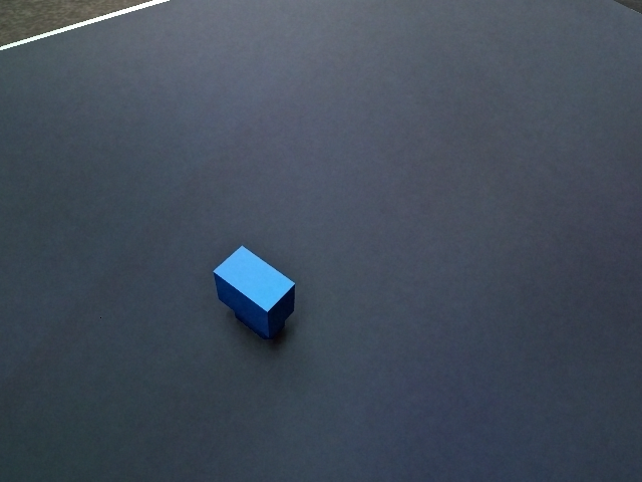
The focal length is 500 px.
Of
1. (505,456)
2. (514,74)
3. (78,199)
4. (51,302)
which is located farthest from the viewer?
(514,74)

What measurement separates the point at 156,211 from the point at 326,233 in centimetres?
6.5

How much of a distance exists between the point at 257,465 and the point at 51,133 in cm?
16.2

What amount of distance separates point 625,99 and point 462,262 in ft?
0.47

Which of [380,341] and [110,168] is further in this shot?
[110,168]

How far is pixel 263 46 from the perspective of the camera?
259 mm

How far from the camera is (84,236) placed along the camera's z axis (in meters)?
0.18

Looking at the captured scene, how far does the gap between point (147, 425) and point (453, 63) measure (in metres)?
0.22

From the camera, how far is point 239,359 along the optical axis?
0.514 ft

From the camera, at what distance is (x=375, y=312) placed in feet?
0.56

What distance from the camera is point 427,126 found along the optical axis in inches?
9.02

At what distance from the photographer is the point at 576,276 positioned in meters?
0.18

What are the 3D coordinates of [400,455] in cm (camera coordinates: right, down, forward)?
(2.3, 6.1, 14.3)

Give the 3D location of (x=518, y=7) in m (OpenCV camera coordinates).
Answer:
(0.117, -0.139, 0.299)

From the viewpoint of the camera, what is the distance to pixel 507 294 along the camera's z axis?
17.7cm

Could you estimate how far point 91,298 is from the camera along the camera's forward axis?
6.55 inches

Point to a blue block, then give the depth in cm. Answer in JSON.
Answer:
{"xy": [259, 291], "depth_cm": 14.2}

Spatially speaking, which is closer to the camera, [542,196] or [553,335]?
[553,335]
